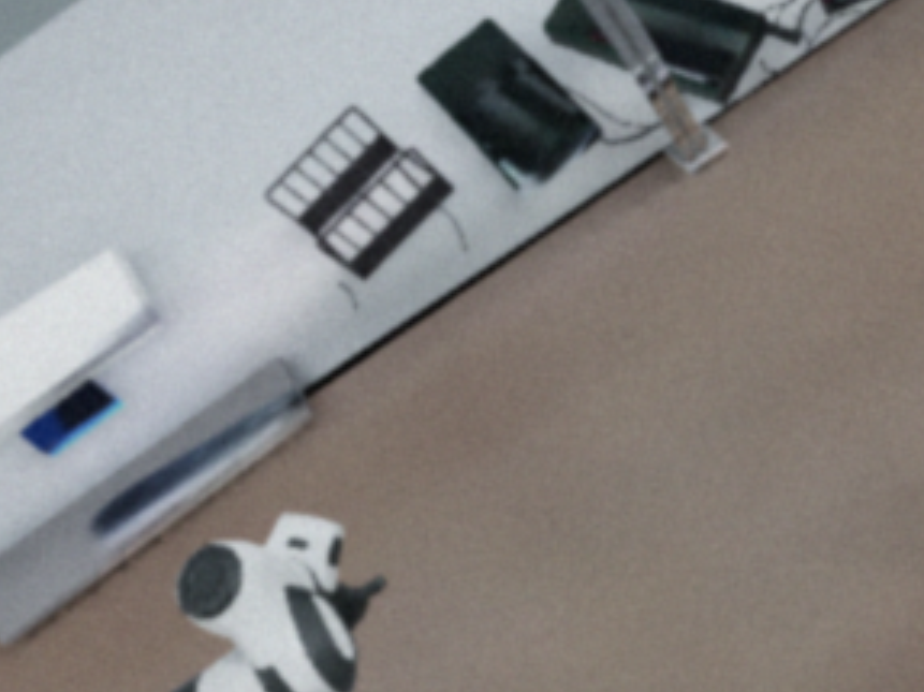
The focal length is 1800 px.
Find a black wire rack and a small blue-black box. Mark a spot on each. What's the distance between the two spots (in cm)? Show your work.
Black wire rack: pixel (320, 214), depth ≈ 253.6 cm
Small blue-black box: pixel (91, 394), depth ≈ 257.2 cm
Gap in the image plane ≈ 41.8 cm
Depth gap = 257.2 - 253.6 = 3.6 cm
Straight-line distance = √(gap in the image plane² + depth gap²) = √(41.8² + 3.6²) = 42.0 cm
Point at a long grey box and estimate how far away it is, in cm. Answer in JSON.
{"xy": [75, 542], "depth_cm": 253.8}
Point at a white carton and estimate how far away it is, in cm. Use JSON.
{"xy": [49, 352], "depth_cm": 258.5}
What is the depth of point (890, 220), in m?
2.36
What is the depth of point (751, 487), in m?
2.34
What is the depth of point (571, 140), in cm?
244.7
